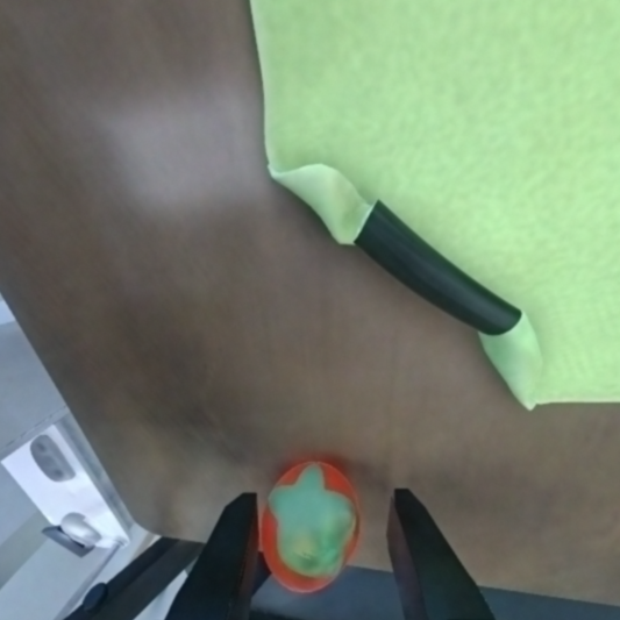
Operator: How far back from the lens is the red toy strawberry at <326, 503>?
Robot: 3.3 inches
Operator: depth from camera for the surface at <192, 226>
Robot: 3.0 inches
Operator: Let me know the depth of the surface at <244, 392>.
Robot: 3.9 inches
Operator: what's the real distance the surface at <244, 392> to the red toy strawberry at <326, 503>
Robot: 2.0 inches
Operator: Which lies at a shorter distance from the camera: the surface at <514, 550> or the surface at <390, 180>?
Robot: the surface at <390, 180>
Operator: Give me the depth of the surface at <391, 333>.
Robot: 3.2 inches
